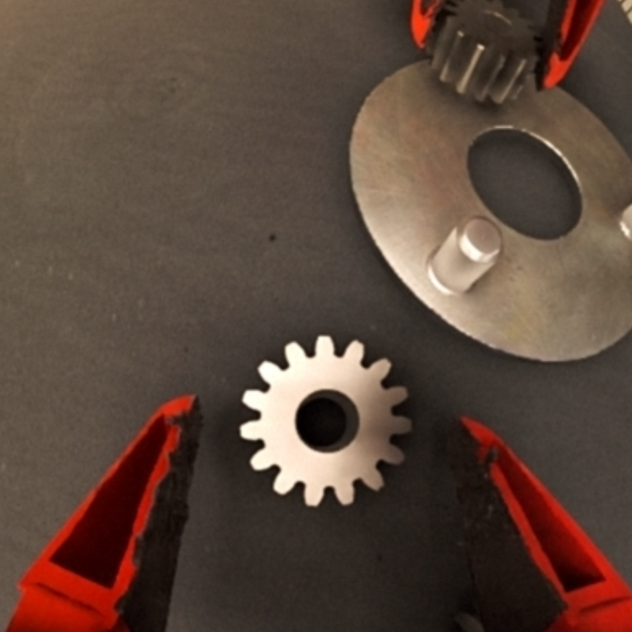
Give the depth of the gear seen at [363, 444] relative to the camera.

around 9.8 centimetres

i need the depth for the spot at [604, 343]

around 12.5 centimetres

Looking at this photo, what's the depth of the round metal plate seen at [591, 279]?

around 13.1 centimetres

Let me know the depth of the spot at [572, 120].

around 15.2 centimetres

